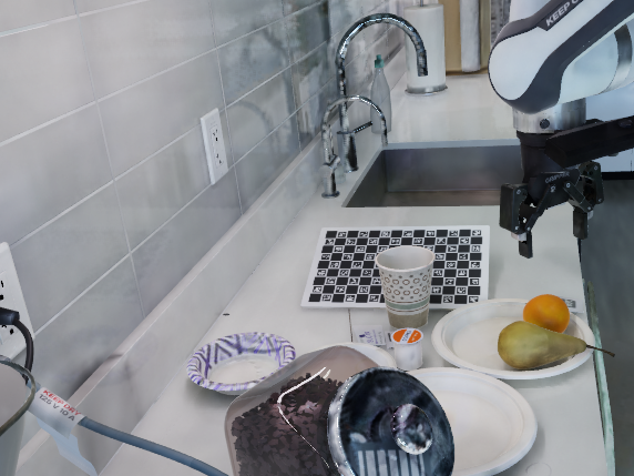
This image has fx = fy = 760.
- the round black lid located at x=387, y=421 depth (from camera): 663 millimeters.
- the green fruit located at x=543, y=345 distance from the round black lid located at x=387, y=421: 399 millimeters.
- the surface at x=154, y=405 distance from lens: 1037 millimeters.
- estimated depth of the green fruit located at x=543, y=345: 986 millimeters.
- 3D distance between the surface at x=185, y=121 and the surface at x=477, y=315: 541 millimeters.
- depth of the surface at x=185, y=121: 1182 millimeters.
